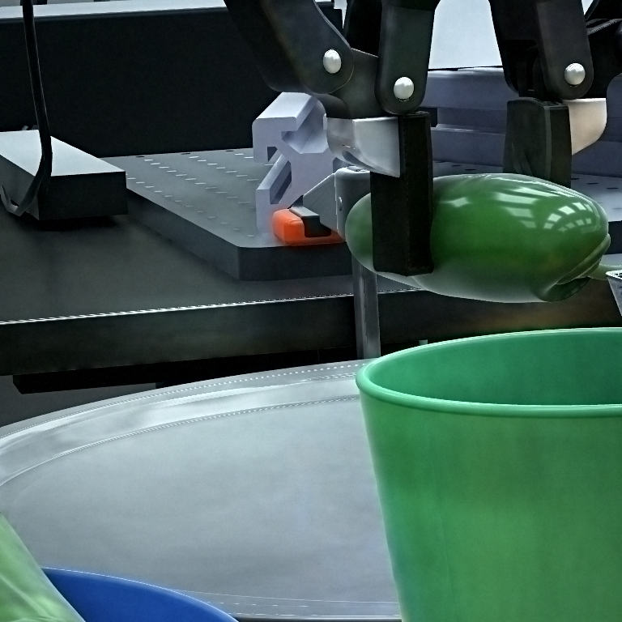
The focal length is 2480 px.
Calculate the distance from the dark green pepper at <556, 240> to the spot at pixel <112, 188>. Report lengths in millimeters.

604 mm.

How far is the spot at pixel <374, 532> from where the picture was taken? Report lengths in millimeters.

643 mm.

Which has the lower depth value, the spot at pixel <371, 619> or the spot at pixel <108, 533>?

The spot at pixel <371, 619>.

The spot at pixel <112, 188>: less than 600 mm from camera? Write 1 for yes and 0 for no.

0

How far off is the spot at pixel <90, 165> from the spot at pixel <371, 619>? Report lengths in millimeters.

670 mm.

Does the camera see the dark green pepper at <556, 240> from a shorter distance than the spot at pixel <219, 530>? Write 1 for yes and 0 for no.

1

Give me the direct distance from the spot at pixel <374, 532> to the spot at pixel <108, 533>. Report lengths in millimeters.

71 mm.

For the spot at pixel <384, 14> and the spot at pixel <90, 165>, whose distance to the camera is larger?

The spot at pixel <90, 165>.

